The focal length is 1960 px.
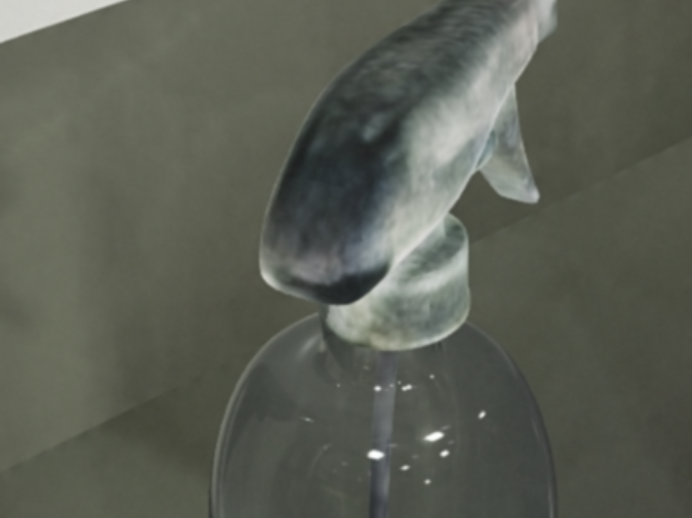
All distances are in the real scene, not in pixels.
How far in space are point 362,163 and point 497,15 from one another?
0.052m

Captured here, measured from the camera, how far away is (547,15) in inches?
15.86

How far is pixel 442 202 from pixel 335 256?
0.029 metres

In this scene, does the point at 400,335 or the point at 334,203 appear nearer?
the point at 334,203

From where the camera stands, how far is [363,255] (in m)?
0.352

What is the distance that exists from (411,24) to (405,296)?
0.053m

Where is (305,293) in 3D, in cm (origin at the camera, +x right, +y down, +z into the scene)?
(-0.7, 0.6, 35.8)

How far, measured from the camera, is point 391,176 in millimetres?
354

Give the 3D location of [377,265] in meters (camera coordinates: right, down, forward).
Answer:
(0.006, 0.001, 0.356)

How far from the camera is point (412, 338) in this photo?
0.382 m

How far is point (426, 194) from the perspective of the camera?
36.4 cm

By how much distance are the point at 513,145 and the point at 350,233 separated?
0.072 meters

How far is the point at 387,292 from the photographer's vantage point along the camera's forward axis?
37.7 cm

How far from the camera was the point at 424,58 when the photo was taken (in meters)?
0.369

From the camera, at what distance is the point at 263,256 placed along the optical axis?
36.0 cm

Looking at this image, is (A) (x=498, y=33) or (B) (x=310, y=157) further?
(A) (x=498, y=33)

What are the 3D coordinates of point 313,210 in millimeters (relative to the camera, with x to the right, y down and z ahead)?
(-6, -9, 352)

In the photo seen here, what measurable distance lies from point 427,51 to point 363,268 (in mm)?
47

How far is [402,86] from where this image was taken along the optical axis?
1.187 ft
